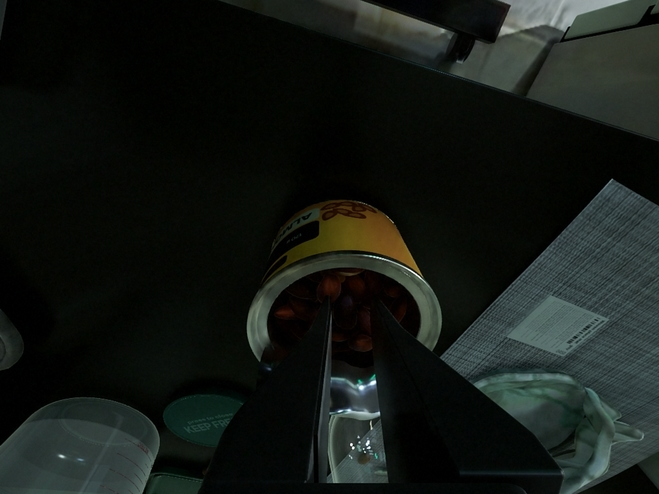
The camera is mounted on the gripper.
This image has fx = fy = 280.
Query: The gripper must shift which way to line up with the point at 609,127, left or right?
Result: right
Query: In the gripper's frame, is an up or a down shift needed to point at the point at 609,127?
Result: up
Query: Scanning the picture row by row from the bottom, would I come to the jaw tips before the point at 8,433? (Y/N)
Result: N.
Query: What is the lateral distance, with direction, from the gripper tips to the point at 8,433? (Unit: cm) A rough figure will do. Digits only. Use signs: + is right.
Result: -32
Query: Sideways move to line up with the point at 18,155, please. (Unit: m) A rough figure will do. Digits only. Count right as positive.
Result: -0.17
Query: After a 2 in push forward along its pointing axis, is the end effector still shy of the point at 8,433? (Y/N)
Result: Y.
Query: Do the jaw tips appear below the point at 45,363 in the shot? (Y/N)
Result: N.
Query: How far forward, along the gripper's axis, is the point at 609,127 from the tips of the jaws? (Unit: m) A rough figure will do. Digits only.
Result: 0.04
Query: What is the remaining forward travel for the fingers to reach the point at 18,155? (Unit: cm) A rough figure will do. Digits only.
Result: 3
